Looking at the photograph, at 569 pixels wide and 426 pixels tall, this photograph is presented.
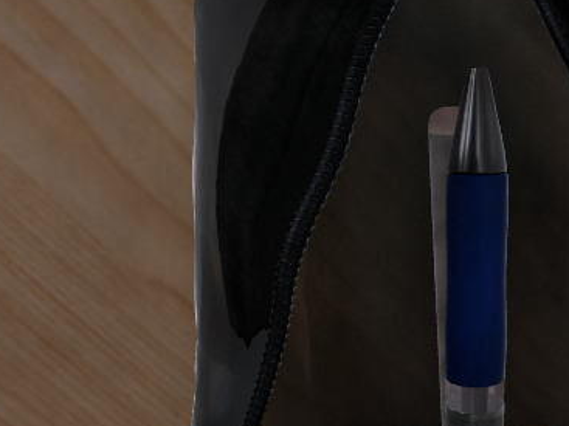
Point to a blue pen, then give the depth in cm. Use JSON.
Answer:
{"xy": [468, 206], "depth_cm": 12.5}

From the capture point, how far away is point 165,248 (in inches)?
7.30

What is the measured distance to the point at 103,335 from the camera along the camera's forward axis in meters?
0.19

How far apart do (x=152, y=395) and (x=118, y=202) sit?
4.8 cm

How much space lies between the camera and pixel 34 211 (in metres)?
0.19

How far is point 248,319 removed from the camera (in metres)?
0.11

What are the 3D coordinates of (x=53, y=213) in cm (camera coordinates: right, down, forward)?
(-5.0, 0.1, 18.9)

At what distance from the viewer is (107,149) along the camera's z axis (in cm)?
18.3

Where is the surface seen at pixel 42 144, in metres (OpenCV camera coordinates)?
(-0.051, -0.014, 0.186)

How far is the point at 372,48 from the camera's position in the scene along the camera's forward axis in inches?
4.11

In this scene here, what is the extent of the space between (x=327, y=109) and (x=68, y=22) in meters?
0.09

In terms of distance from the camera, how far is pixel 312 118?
0.10 m

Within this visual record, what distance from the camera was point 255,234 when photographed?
10.5 cm
